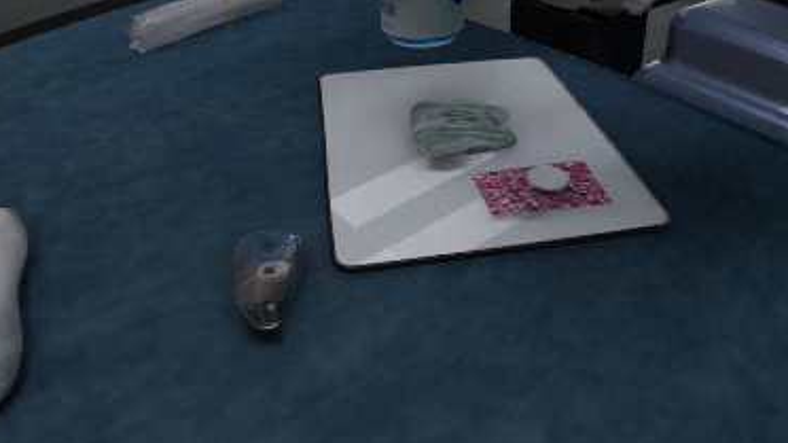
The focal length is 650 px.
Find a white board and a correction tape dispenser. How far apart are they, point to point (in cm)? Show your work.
White board: at (378, 170), depth ≈ 47.4 cm
Correction tape dispenser: at (259, 282), depth ≈ 35.7 cm
Difference across the image ≈ 9.1 cm
Depth difference = 47.4 - 35.7 = 11.7 cm
Straight-line distance = sqrt(difference across the image^2 + depth difference^2) = sqrt(9.1^2 + 11.7^2) = 14.8 cm
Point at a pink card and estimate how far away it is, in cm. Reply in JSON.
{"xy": [513, 198], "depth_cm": 43.5}
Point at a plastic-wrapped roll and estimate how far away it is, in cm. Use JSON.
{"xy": [155, 28], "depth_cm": 71.5}
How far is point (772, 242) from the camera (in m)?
0.397
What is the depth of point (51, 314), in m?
0.351
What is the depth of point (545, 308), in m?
0.355
